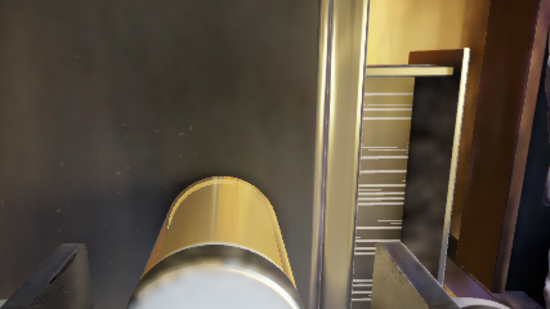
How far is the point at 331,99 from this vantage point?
0.620 ft

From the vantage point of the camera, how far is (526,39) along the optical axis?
102.0cm

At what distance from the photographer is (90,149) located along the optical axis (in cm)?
18.0

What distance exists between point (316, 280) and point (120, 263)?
0.081 meters

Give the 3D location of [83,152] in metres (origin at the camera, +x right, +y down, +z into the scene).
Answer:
(-0.074, 0.000, 0.180)

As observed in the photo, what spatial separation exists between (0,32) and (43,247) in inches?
3.23

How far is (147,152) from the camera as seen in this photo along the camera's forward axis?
183mm

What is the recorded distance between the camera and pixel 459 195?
1.474 meters

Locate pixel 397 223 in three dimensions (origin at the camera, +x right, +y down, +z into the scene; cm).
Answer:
(20.4, 12.4, 85.3)

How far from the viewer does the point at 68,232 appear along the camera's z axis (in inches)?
7.30

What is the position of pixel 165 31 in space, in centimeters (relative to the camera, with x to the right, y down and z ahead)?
(-4.0, -4.3, 17.6)

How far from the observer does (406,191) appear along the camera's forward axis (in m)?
0.836

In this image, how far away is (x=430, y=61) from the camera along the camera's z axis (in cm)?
74.8

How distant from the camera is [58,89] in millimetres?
175
